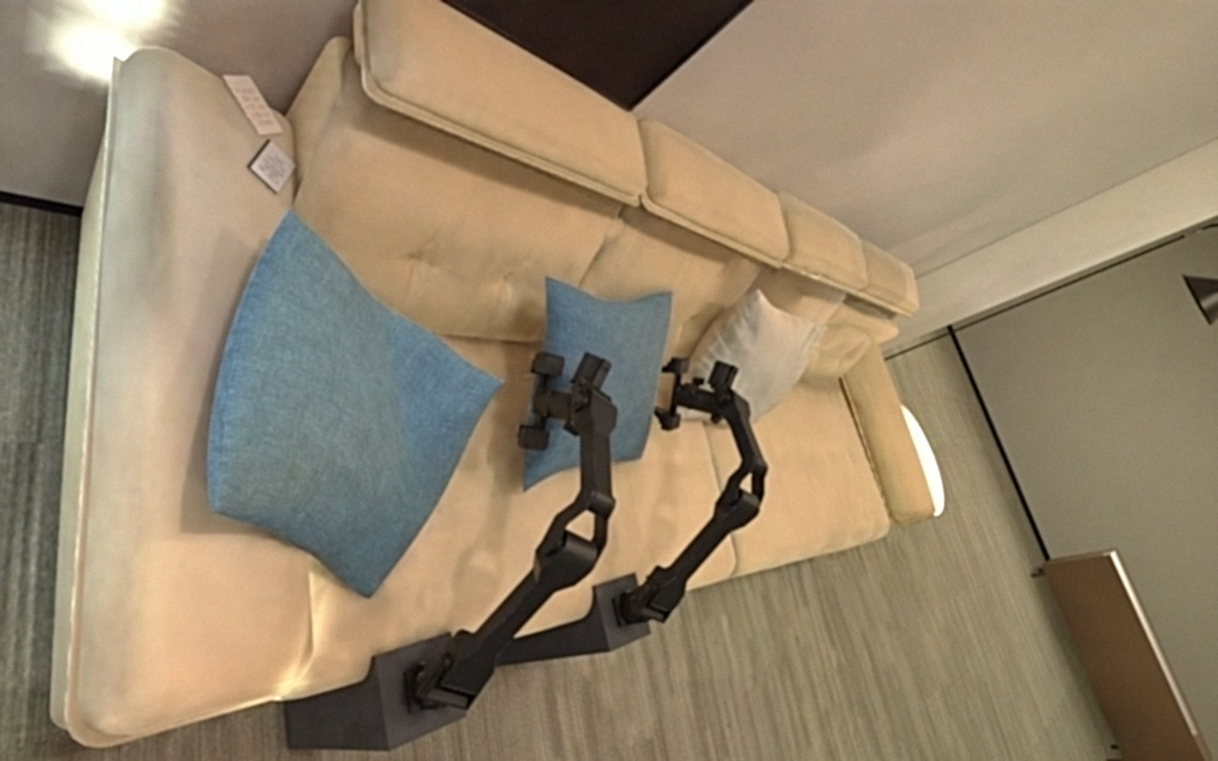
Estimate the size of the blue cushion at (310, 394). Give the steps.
Physical span ≈ 35.7 cm
Opposite edges: (225, 346), (453, 474)
Span in pixels = √((453 - 225)² + (474 - 346)²) = 261 px
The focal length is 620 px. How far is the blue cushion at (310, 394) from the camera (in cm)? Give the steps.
Depth = focal length · physical span / span in pixels = 620 · 35.7 / 261 = 84.8 cm
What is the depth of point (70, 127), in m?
1.093
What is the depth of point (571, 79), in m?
1.177
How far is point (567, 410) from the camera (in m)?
1.079
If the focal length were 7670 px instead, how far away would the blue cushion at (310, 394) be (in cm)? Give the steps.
Depth = focal length · physical span / span in pixels = 7670 · 35.7 / 261 = 1049.1 cm
